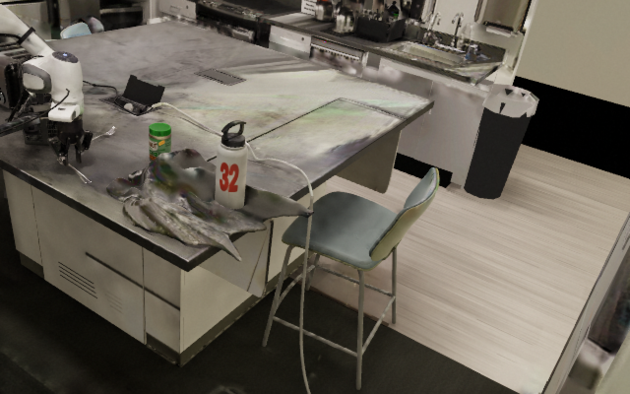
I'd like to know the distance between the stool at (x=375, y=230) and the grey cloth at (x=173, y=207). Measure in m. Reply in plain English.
I'd say 1.01 meters.
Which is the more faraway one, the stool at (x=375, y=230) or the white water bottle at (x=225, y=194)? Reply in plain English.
My answer is the stool.
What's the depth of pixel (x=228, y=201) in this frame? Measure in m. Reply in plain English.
I'd estimate 1.69 meters.
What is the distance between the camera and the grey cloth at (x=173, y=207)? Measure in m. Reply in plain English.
1.61 meters from the camera.
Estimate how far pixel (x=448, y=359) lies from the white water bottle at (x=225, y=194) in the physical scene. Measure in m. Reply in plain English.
Just about 1.52 meters.
